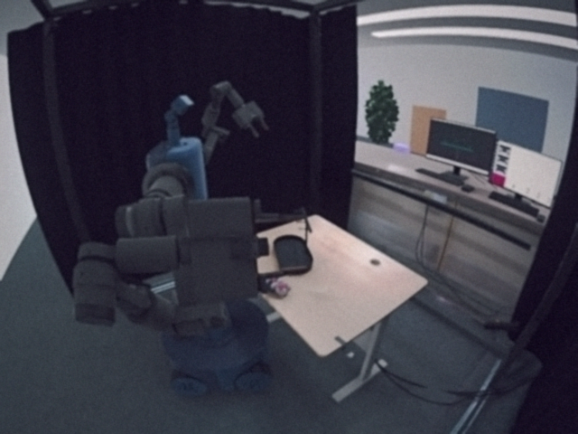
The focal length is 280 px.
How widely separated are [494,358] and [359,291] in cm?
118.0

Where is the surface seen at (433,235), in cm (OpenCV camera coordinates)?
(117.0, 14.9, 200.9)

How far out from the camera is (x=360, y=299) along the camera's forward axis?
0.994 m

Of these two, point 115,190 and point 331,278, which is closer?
point 331,278

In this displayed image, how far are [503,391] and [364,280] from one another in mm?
1122

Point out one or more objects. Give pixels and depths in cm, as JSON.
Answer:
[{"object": "screen", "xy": [547, 166], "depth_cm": 127.5}, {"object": "keyboard", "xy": [453, 181], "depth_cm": 190.0}, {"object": "black oval tray", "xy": [289, 246], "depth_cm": 134.6}]

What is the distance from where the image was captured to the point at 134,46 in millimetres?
1374

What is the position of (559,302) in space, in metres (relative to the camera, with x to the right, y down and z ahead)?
(1.516, 0.478, 0.953)

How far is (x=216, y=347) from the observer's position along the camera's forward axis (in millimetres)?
1198

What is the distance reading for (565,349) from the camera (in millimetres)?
720

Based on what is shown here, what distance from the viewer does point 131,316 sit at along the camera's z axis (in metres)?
0.412

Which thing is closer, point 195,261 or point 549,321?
point 195,261

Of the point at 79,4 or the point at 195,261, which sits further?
the point at 79,4

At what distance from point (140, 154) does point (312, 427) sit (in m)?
1.931

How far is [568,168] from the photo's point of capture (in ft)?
2.779

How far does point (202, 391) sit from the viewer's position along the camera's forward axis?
1.157 metres

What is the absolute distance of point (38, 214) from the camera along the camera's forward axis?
134.6 cm

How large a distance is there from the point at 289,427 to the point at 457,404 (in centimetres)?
88.9
